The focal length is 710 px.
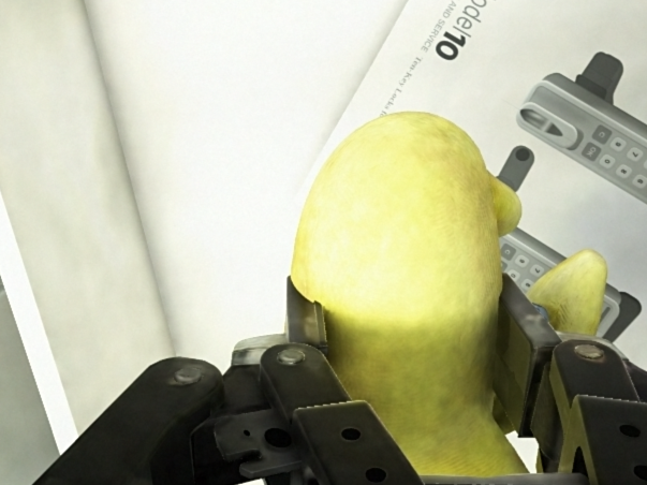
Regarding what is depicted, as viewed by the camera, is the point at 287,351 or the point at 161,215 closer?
the point at 287,351

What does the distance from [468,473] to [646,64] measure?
0.192 m

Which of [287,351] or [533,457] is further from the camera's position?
[533,457]

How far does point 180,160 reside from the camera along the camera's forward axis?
1.161ft

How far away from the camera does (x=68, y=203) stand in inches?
12.43

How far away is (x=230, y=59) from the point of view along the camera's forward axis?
1.078 feet

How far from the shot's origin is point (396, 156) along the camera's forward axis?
0.488ft

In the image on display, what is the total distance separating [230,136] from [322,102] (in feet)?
0.163

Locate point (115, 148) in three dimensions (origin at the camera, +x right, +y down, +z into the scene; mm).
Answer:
(-106, -48, 354)

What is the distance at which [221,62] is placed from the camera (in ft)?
1.084

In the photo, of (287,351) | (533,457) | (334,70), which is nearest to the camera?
(287,351)

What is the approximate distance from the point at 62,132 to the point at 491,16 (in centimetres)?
19.1

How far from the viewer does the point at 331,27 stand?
12.26 inches

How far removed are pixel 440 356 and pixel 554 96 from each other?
0.180 metres

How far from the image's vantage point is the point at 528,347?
0.142 m

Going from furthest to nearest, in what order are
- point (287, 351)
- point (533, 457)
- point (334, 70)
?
point (533, 457), point (334, 70), point (287, 351)

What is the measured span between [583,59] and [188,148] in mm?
182

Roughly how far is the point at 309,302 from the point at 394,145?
0.125 ft

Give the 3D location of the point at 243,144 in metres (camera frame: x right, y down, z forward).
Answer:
(-0.039, -0.048, 0.342)

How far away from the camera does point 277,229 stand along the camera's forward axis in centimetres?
35.3

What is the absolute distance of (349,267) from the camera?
5.85 inches

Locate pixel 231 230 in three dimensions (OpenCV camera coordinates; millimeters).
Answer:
(-47, -6, 360)

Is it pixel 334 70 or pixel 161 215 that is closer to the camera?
pixel 334 70
